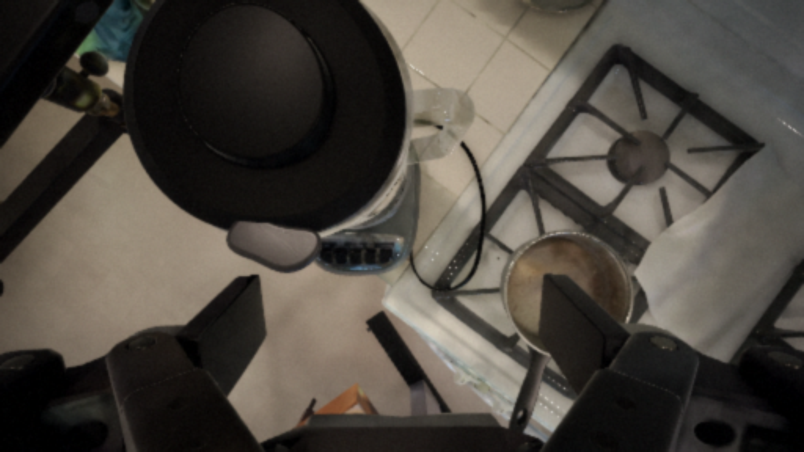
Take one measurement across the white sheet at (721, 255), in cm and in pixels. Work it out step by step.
Actual size: about 28.5 cm
Opposite edges: (656, 320), (796, 183)
Size in pixels = sqrt((796 - 656)^2 + (320 - 183)^2) = 196 px
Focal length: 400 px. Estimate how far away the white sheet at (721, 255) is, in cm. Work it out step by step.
Distance from the camera = focal length * actual size / size in pixels = 400 * 28.5 / 196 = 58.2 cm
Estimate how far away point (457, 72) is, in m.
0.573
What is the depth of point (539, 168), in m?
0.576
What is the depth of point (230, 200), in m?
0.190
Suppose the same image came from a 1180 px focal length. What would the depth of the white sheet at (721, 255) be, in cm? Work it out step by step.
Distance from the camera = focal length * actual size / size in pixels = 1180 * 28.5 / 196 = 171.6 cm
